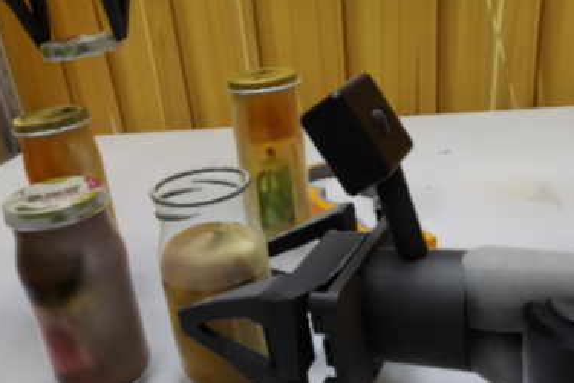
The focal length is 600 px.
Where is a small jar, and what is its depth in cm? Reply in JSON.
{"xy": [57, 278], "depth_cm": 32.0}
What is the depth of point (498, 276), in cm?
24.2
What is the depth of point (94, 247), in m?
0.325
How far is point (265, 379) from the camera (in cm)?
29.3
